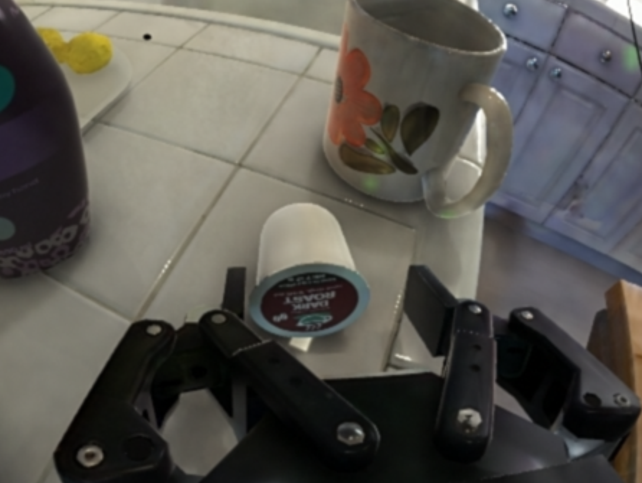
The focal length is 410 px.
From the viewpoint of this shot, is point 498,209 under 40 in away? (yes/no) no
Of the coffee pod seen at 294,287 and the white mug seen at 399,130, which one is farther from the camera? the white mug
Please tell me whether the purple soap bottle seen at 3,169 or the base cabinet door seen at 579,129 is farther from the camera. the base cabinet door
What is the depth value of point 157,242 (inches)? approx. 7.7 in
